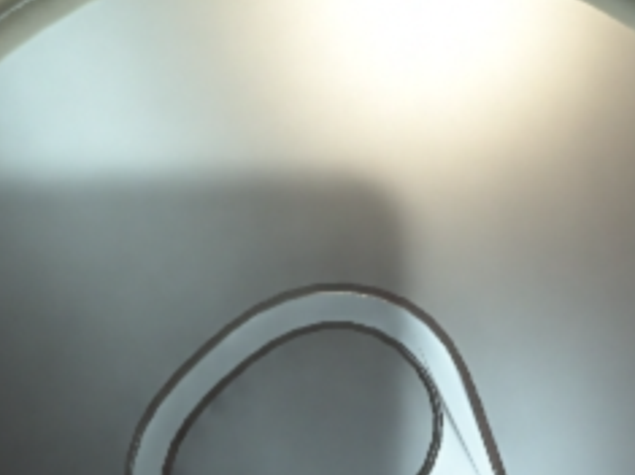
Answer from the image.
| 3D dist the point at x=512, y=195 to the point at x=149, y=179 | 2 cm. |
| measured depth of the point at x=303, y=192 | 11 cm. |
| the point at x=149, y=179 camera distance | 11 cm. |
| viewer distance to the point at x=455, y=422 | 10 cm. |
| the point at x=474, y=171 camera distance | 11 cm. |
| the point at x=512, y=195 z distance from camera | 11 cm. |
